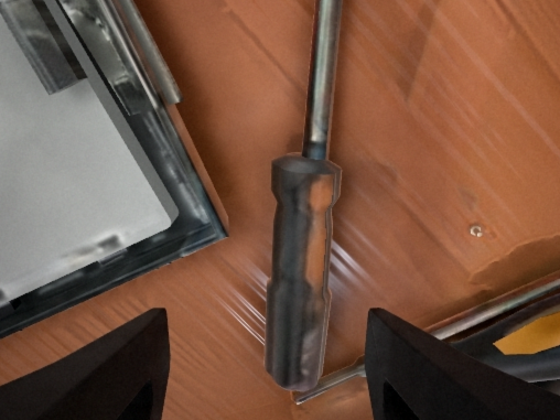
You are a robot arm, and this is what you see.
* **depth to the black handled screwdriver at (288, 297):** 136 mm.
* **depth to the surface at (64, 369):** 58 mm.
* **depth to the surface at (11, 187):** 121 mm.
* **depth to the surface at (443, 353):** 66 mm.
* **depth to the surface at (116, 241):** 127 mm.
